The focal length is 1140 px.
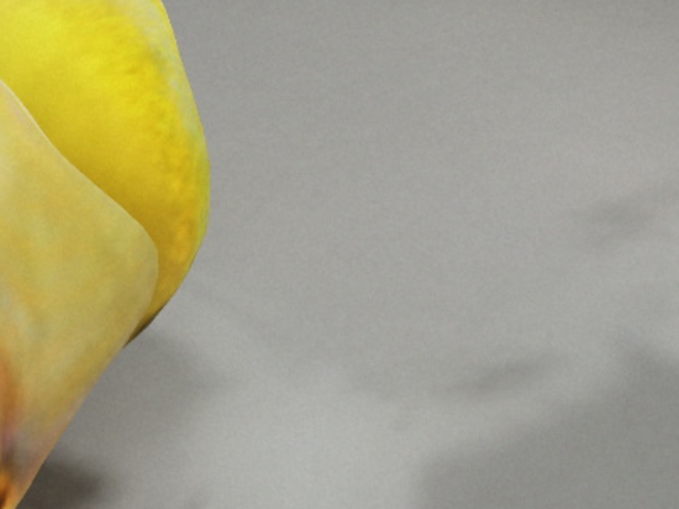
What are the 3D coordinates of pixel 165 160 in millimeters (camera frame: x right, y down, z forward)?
(-24, -13, 158)

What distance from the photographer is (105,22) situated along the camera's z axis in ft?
0.523

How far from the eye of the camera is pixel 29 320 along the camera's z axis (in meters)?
0.137

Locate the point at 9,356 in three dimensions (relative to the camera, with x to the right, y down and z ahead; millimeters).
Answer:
(-38, 12, 134)

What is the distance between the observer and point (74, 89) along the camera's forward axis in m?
0.158

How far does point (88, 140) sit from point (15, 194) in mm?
24

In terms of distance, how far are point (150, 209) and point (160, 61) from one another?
0.020m

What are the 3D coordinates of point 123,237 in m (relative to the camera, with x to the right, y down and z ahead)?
(-0.028, -0.002, 0.148)

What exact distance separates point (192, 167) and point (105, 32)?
0.022 m

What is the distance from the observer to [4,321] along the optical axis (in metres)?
0.133

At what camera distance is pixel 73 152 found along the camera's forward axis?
158 mm

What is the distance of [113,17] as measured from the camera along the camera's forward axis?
160mm

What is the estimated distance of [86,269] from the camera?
14.4 centimetres

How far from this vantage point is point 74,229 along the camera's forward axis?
0.143 meters

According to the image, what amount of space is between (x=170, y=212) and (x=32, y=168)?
25mm

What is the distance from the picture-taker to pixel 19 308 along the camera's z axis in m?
0.135
